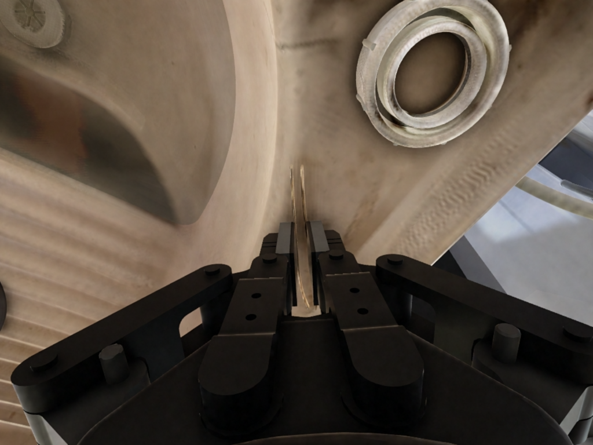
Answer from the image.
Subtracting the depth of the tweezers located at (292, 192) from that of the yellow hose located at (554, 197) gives twenty-six centimetres.
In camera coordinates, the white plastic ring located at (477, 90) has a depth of twelve centimetres.
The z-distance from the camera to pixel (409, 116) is twelve centimetres.
